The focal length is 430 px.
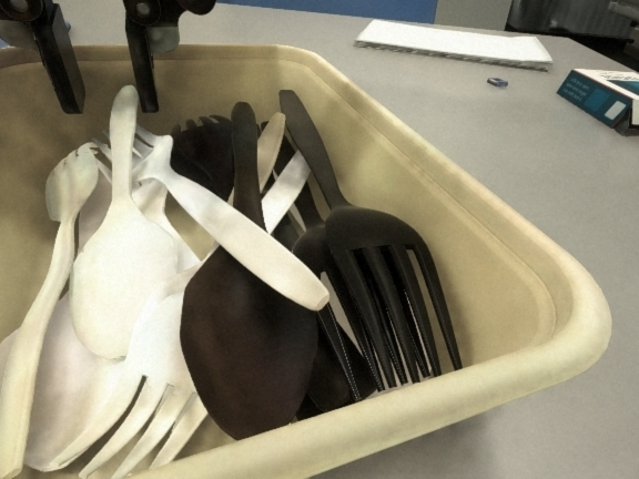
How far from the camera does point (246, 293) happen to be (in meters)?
0.122

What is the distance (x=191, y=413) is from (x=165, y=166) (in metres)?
0.090

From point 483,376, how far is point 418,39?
0.512 metres

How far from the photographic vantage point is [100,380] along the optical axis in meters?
0.116

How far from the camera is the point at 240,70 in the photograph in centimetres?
22.7

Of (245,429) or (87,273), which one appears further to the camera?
(87,273)

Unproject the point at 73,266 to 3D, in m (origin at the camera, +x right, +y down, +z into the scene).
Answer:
(-0.076, 0.008, 0.138)

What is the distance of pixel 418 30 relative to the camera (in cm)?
54.0

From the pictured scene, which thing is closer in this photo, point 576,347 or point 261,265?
point 576,347

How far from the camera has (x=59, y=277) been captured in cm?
12.9

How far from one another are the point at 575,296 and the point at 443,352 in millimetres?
43

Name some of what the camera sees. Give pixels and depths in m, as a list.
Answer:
- white plastic spoon (137, 271): 0.129 m
- black plastic fork (374, 231): 0.119 m
- white paper napkin (373, 34): 0.494 m
- white plastic utensil (300, 278): 0.101 m

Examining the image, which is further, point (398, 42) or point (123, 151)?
point (398, 42)

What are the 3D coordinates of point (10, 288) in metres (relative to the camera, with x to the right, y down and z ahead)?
(-0.091, 0.015, 0.133)

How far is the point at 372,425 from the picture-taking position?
59 millimetres

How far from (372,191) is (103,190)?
0.115 meters

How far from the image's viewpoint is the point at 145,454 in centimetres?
9.1

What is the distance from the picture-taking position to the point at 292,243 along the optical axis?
0.512ft
